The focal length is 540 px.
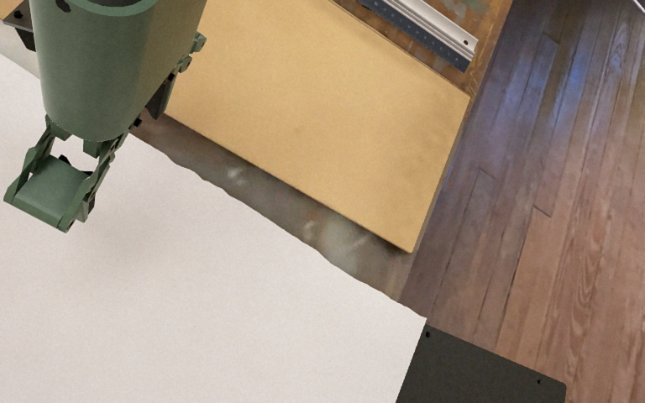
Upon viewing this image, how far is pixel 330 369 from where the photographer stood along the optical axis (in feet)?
1.347

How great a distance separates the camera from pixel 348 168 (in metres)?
0.462

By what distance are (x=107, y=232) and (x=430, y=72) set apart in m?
0.328

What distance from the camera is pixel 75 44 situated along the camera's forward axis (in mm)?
188

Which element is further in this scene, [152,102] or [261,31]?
[261,31]

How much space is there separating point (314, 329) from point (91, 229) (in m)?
0.176

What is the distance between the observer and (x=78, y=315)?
0.356 meters

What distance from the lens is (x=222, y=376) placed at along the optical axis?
0.380m

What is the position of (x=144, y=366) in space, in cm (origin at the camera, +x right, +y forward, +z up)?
(-11.9, 36.3, -11.1)

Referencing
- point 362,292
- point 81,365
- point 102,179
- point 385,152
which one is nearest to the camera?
point 102,179

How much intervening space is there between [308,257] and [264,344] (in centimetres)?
7.5

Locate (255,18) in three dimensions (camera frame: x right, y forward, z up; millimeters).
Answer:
(-57, 465, 157)

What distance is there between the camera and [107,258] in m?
0.372

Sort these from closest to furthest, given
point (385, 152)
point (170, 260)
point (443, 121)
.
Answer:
point (170, 260) → point (385, 152) → point (443, 121)

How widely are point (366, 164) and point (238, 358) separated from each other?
19.3cm

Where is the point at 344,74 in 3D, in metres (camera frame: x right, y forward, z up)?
(0.020, 0.485, 0.114)

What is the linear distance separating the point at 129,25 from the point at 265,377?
28.1cm

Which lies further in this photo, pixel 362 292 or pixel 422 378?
pixel 422 378

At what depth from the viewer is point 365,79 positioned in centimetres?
49.2

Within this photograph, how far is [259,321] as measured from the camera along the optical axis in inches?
15.74

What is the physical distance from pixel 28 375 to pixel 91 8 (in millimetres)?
261

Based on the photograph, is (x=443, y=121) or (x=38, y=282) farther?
(x=443, y=121)

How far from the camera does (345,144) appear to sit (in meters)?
0.467
